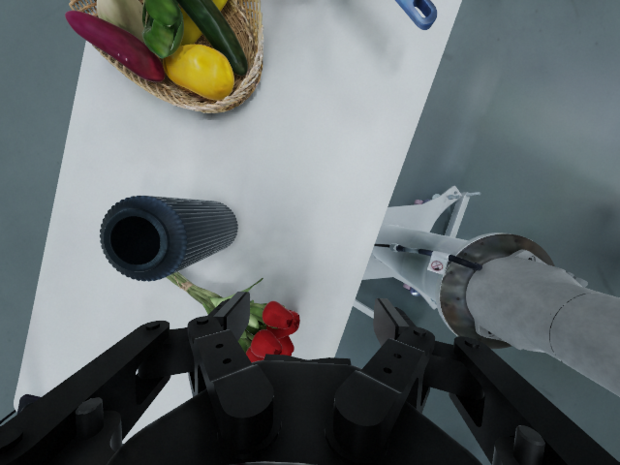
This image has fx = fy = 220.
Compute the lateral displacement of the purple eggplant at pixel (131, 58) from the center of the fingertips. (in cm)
27.0 left
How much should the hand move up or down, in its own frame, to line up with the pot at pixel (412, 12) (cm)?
32.7 up
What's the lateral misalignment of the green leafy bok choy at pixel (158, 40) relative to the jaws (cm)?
21.5 left
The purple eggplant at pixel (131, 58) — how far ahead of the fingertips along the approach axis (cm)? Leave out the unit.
20.1
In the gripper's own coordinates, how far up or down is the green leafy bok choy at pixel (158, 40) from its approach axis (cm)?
29.5 up
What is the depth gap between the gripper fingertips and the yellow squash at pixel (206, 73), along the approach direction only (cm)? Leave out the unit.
20.4
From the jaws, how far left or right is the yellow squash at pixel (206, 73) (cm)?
15.9 left
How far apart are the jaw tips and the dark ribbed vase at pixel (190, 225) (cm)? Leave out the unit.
18.5
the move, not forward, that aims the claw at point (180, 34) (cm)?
19.3 left; 31.4 up
